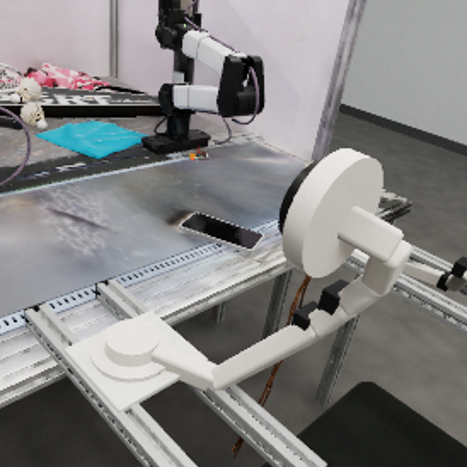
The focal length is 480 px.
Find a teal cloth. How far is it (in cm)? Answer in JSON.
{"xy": [103, 142], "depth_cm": 124.7}
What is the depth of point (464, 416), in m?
1.65
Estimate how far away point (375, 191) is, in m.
0.39
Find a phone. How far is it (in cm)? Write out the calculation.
Pixel: (237, 237)
Opposite edges: (184, 219), (258, 244)
Apparent size = sqrt((258 - 184)^2 + (244 - 219)^2) = 78 px
Physical size: about 15.8 cm
Depth = focal length * physical size / apparent size = 480 * 15.8 / 78 = 97.2 cm
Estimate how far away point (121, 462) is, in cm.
133.2
